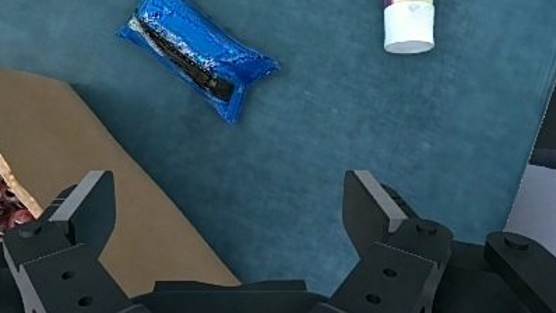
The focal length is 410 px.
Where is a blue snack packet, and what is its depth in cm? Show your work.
Position in the image: (242, 66)
Opposite edges: (139, 4), (247, 88)
Size in the image = sqrt((247 - 139)^2 + (88 - 4)^2) = 137 px
Physical size ≈ 10.3 cm
Depth = focal length * physical size / size in the image = 410 * 10.3 / 137 = 30.8 cm
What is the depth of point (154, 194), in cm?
30.4
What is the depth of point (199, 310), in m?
0.08
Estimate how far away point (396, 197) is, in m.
0.13
